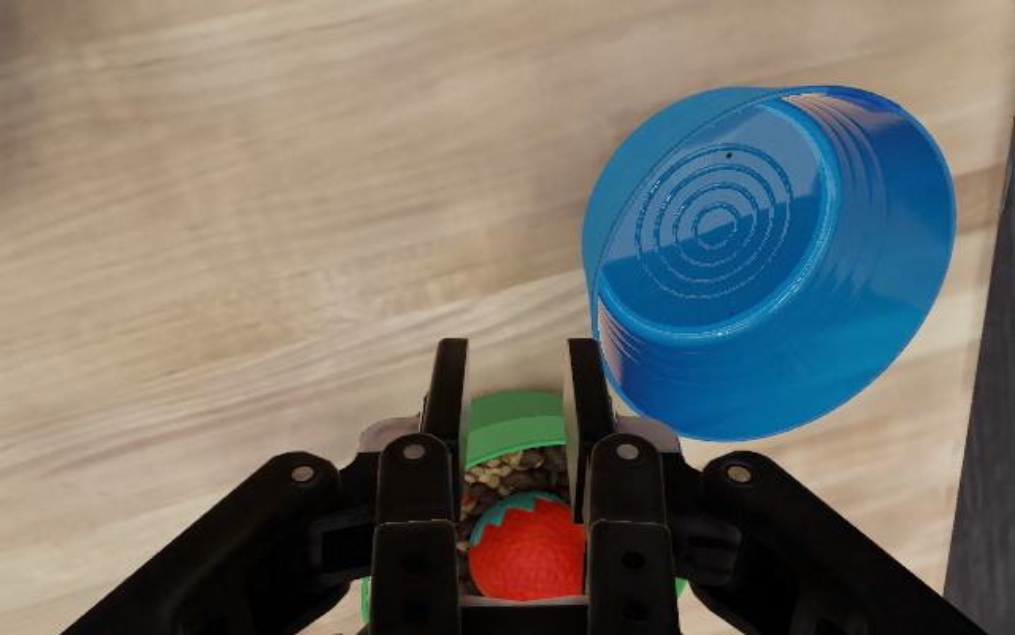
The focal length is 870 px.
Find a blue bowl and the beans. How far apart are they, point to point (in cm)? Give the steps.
Blue bowl: at (766, 291), depth ~ 32.2 cm
Beans: at (538, 478), depth ~ 31.7 cm
Gap across the image ~ 10.9 cm
Depth gap = 32.2 - 31.7 = 0.5 cm
Distance = sqrt(gap across the image**2 + depth gap**2) = sqrt(10.9**2 + 0.5**2) = 10.9 cm
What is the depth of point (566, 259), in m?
0.301
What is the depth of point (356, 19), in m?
0.247
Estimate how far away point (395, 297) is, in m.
0.293
